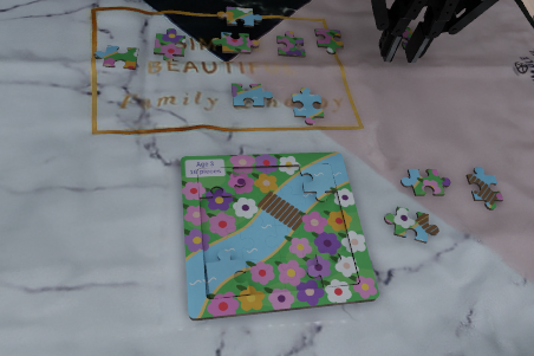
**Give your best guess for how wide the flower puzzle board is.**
14.8 centimeters

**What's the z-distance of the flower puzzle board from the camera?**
37.3 centimeters

